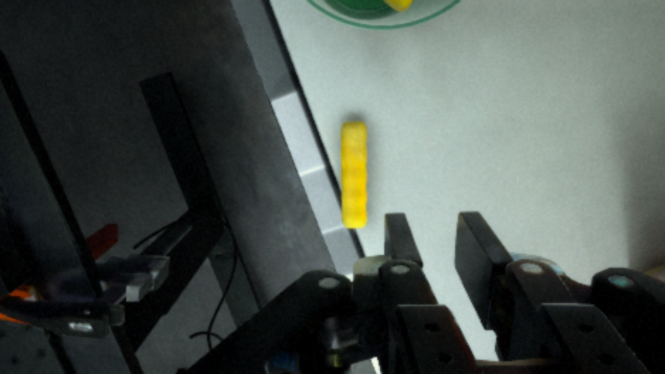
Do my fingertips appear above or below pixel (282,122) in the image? In the image, the fingertips are below pixel (282,122).
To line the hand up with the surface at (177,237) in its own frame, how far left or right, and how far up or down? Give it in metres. The gripper should go 0.206 metres to the left and 0.172 metres down.
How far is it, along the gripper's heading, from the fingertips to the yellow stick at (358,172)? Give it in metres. About 0.081 metres along the axis.
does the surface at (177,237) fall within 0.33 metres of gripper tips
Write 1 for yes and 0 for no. 0
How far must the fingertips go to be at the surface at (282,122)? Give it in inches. It measures 6.6 inches.
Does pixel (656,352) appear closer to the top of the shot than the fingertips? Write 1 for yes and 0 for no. 0.
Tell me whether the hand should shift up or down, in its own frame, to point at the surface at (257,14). Move the gripper up.
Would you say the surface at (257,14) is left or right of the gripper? Looks like left.
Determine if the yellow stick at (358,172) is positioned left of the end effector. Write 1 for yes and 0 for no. 1
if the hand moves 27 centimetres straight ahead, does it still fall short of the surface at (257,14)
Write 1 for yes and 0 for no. 0
